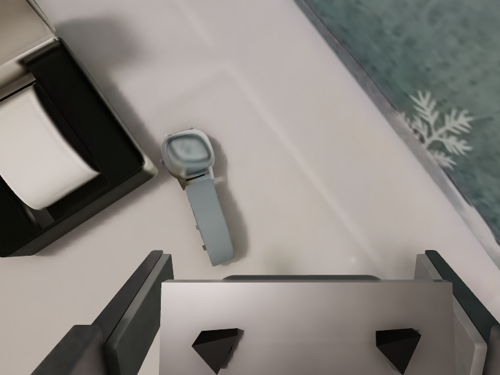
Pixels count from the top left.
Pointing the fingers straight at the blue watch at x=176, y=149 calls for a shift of eight centimetres left and one centimetre up.
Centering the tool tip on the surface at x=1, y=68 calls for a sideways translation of eighteen centimetres left.
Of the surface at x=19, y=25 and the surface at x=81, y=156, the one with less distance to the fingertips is the surface at x=81, y=156.
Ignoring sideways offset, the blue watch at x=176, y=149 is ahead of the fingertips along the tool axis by fourteen centimetres.
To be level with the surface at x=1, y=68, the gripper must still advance twelve centimetres.
